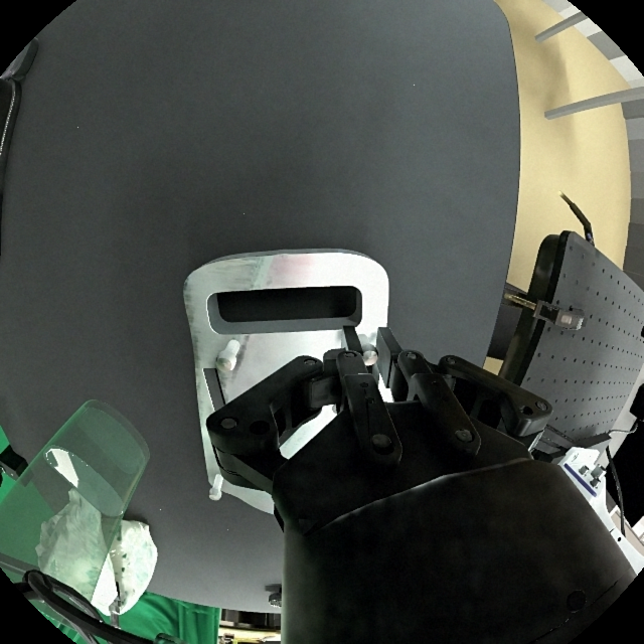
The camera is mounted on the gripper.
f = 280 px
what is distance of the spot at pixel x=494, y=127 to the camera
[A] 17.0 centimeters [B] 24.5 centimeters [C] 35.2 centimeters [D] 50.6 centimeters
A
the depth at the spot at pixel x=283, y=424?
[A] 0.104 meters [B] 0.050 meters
A
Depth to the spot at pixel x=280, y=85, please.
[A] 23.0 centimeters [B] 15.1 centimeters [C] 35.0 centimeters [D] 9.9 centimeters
B
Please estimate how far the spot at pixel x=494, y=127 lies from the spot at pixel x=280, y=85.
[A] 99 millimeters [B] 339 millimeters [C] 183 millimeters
C
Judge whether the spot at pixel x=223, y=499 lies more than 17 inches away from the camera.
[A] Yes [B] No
B
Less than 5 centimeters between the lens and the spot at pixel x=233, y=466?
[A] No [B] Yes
A
